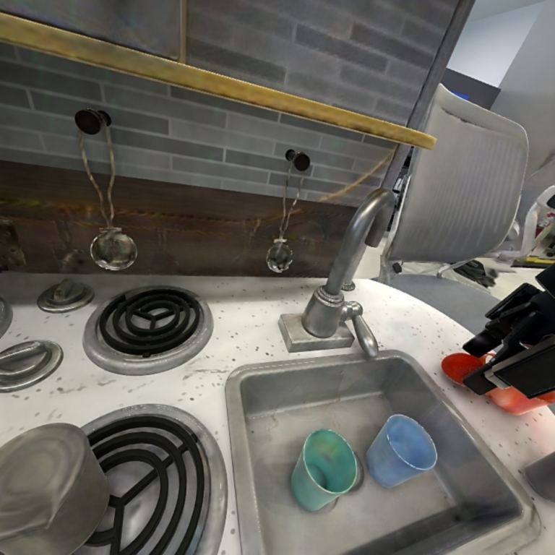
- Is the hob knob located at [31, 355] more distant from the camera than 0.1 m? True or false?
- True.
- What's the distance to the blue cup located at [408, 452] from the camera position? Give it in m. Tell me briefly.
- Approximately 0.267 m.
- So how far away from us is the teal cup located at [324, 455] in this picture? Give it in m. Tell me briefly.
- Around 0.248 m.
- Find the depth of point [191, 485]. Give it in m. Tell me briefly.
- About 0.174 m.
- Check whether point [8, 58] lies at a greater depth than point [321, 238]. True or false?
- False.
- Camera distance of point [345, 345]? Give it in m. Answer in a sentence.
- Its depth is about 0.322 m.
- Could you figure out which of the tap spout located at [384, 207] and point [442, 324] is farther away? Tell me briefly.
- Point [442, 324], I'd say.
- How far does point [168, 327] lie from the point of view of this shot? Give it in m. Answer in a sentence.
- The camera is 0.271 m from point [168, 327].
